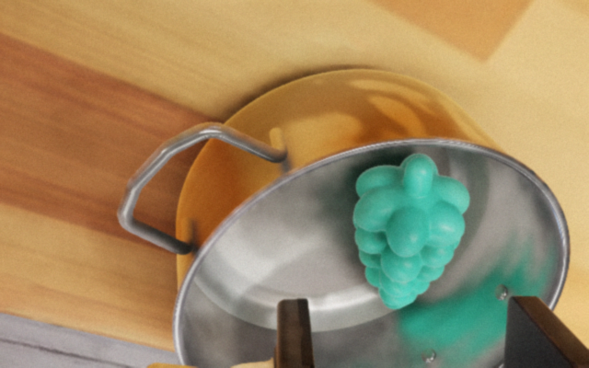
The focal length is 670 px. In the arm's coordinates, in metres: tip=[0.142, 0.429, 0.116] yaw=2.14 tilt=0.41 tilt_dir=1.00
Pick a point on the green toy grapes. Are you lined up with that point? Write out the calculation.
Green toy grapes: at (427, 209)
Spot straight below the gripper: (318, 133)
Error right in the image ~ 0.030 m
Error up in the image ~ -0.013 m
Image right, in the arm's axes = (cos(yaw), sin(yaw)) = (cos(2.14), sin(2.14)) = (-0.539, 0.842)
Image up, in the arm's axes = (-sin(yaw), cos(yaw)) = (-0.842, -0.539)
Move = error right * image right + error up * image up = 0.030 * (-0.539, 0.842) + (-0.013) * (-0.842, -0.539) = (-0.005, 0.032) m
Goal = tip + move = (0.142, 0.429) + (-0.005, 0.032) = (0.137, 0.461) m
Distance to move = sqrt((-0.005)**2 + 0.032**2) = 0.032 m
Lined up (within 0.02 m)? 0.032 >= 0.02, so no
